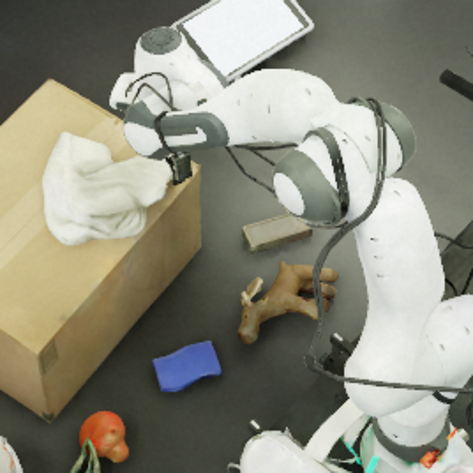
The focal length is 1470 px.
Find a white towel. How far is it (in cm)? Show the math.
Location: (112, 203)
Edges: (42, 181), (146, 210)
Span in the image = √((146 - 42)² + (210 - 181)²) = 108 px
Physical span ≈ 19.5 cm
Depth = focal length · physical span / span in the image = 1470 · 19.5 / 108 = 265.4 cm
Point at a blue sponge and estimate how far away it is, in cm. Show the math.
Location: (189, 371)
Edges: (157, 378), (216, 355)
Span in the image = √((216 - 157)² + (378 - 355)²) = 63 px
Physical span ≈ 11.7 cm
Depth = focal length · physical span / span in the image = 1470 · 11.7 / 63 = 273.0 cm
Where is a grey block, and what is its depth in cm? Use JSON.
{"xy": [276, 237], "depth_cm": 286.6}
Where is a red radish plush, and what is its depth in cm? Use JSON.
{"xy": [110, 445], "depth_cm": 256.3}
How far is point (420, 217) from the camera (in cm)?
202.7
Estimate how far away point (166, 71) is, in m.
2.36
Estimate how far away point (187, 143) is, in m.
2.24
